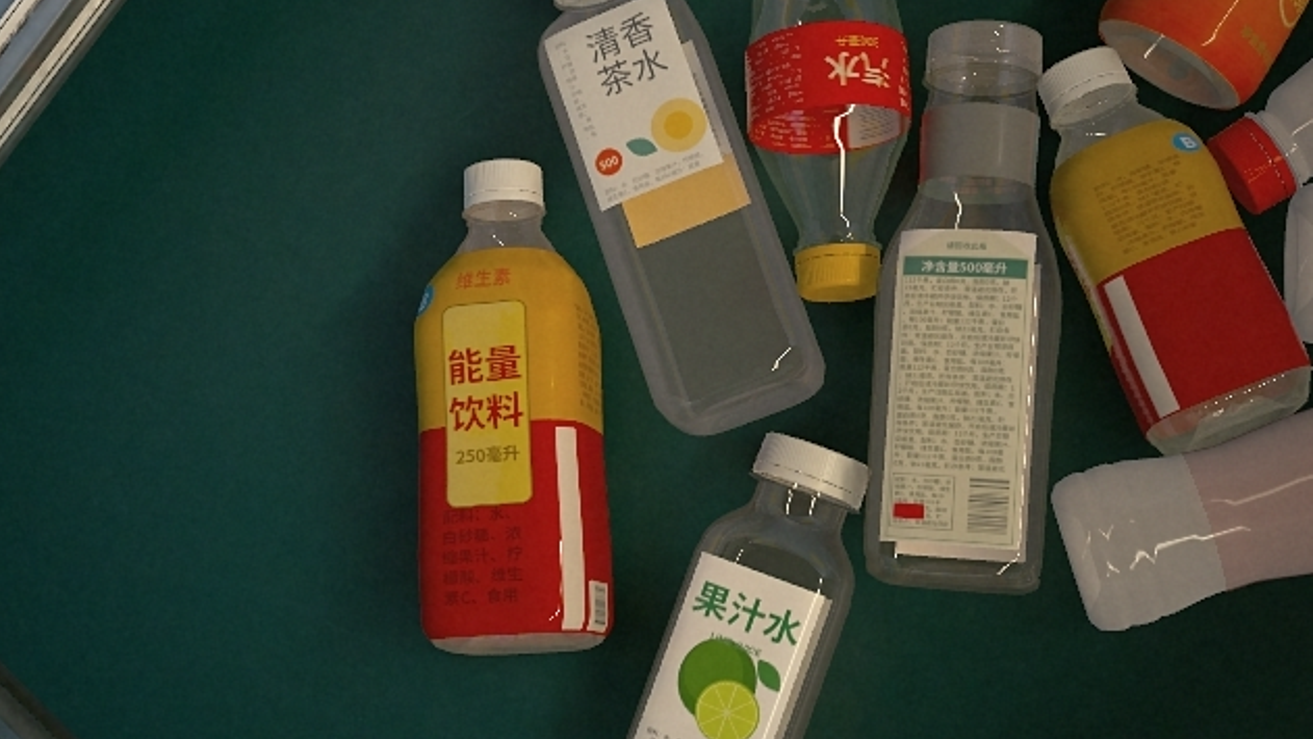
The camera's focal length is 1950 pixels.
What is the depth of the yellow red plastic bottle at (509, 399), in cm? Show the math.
Physical span ≈ 16.9 cm
Opposite edges: (502, 200), (518, 653)
Span in pixels = √((518 - 502)² + (653 - 200)²) = 453 px
Depth = focal length × physical span / span in pixels = 1950 × 16.9 / 453 = 72.7 cm
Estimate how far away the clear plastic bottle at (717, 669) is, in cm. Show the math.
Physical span ≈ 5.8 cm
Opposite edges: (659, 648), (815, 704)
Span in pixels = √((815 - 659)² + (704 - 648)²) = 166 px
Depth = focal length × physical span / span in pixels = 1950 × 5.8 / 166 = 68.1 cm
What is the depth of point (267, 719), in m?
0.771
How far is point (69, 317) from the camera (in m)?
0.827
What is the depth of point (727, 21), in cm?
76.4
